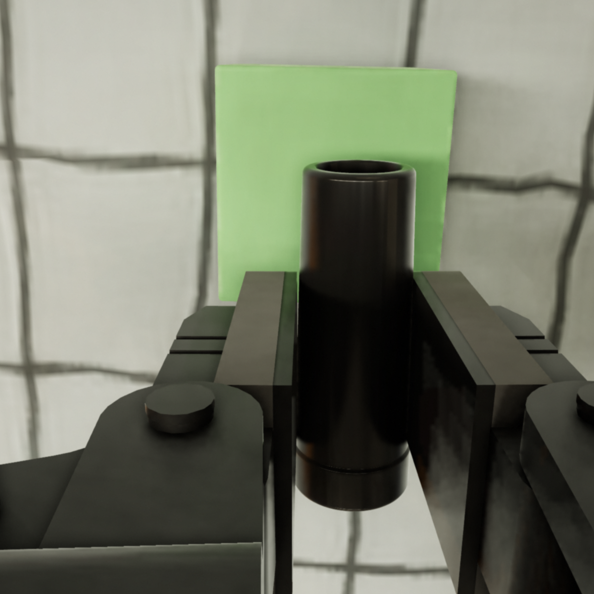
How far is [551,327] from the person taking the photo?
5.93 inches

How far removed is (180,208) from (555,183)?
0.252 feet

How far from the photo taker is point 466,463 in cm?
6.2

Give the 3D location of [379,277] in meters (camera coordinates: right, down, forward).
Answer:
(0.010, -0.002, 0.081)

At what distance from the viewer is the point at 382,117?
100 millimetres

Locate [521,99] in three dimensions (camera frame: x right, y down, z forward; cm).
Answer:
(4.4, -3.9, 13.6)

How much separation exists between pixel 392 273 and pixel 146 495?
0.154ft

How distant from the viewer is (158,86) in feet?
0.442

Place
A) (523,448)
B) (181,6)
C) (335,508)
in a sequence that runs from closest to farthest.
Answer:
(523,448) → (335,508) → (181,6)

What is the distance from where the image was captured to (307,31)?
0.131 m

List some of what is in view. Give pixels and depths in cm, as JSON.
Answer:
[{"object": "black cylinder", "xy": [348, 199], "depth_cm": 7.8}]

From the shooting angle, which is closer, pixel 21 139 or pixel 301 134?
pixel 301 134

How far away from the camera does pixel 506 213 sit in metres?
0.143

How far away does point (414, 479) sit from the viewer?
16.3 centimetres

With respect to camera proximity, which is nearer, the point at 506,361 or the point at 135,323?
the point at 506,361

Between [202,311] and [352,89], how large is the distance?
1.55 inches

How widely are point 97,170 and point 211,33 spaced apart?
3.5 cm

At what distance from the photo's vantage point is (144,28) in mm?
131
